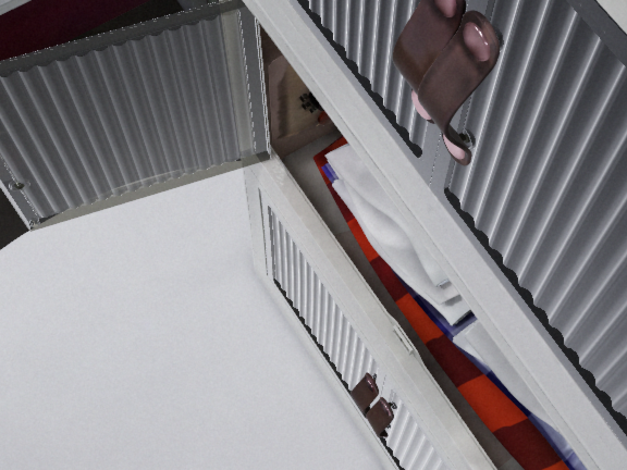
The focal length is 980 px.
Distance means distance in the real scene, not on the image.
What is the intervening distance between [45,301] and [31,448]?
159 mm

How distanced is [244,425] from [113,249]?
249 millimetres

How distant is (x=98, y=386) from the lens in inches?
40.76

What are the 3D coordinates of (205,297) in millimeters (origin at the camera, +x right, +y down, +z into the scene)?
(-118, 68, 1076)

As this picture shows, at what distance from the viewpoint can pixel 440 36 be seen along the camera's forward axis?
0.37 meters

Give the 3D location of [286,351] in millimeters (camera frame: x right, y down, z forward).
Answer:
(-28, 125, 1051)

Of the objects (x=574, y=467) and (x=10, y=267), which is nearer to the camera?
(x=574, y=467)

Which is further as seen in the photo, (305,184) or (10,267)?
(10,267)

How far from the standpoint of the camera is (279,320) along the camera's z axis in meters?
1.06

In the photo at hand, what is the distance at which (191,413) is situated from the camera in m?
1.02

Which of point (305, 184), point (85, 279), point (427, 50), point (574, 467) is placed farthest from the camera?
point (85, 279)

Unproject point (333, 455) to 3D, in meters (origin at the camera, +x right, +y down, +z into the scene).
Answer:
(0.021, 0.226, 1.006)

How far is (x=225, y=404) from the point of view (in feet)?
3.37

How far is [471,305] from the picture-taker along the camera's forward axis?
0.52 meters

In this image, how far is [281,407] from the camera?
1.03 m

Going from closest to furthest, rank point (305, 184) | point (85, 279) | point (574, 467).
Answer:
point (574, 467) → point (305, 184) → point (85, 279)

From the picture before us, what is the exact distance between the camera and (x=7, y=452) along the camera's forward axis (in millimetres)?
1007

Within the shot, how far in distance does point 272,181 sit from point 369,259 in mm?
99

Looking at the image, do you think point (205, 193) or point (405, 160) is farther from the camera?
point (205, 193)

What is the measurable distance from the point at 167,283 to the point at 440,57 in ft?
2.47

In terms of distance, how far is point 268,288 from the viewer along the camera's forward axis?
106.8cm

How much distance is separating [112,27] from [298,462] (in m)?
1.36

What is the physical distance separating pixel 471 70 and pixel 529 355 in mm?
174
